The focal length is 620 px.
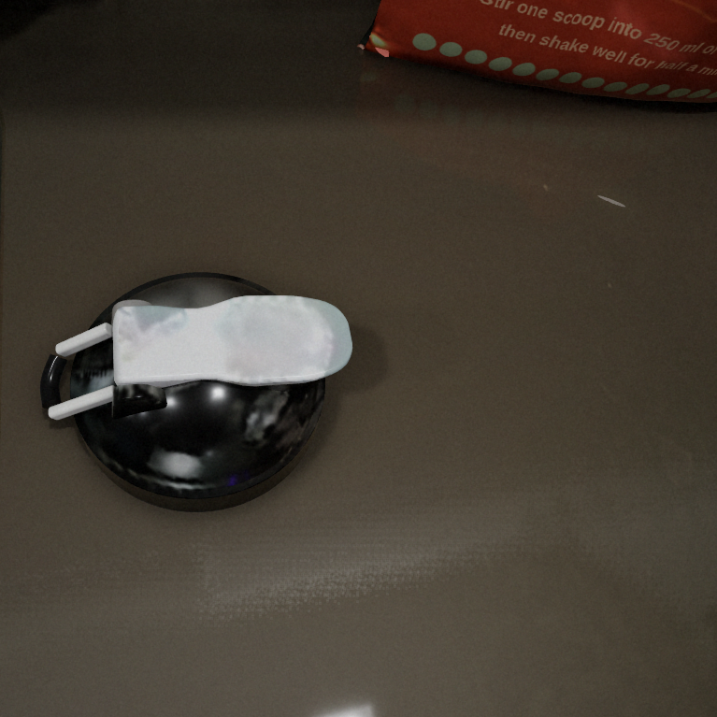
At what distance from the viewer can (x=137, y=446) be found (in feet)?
0.70

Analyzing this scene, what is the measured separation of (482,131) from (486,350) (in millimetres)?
143

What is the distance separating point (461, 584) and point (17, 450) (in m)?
0.18

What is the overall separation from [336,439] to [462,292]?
0.329ft

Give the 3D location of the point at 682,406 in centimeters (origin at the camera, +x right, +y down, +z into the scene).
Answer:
(15.7, 2.3, 30.1)

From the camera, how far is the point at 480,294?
0.31 metres

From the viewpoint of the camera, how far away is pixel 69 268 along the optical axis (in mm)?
269

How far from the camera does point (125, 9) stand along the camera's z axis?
345 mm

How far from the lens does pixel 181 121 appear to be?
318mm

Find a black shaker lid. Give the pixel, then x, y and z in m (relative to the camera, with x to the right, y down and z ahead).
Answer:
[209,414], at (-0.051, 0.019, 0.214)

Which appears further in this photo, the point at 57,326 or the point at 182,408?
the point at 57,326

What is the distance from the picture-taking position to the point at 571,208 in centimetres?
34.5

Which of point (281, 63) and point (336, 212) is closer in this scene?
point (336, 212)

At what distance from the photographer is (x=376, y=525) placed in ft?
0.81

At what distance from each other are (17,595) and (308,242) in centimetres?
18.7

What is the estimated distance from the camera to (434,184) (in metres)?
0.33

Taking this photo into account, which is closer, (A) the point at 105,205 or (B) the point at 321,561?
(B) the point at 321,561

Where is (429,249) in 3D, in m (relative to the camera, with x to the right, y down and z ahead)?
(0.036, -0.055, 0.313)
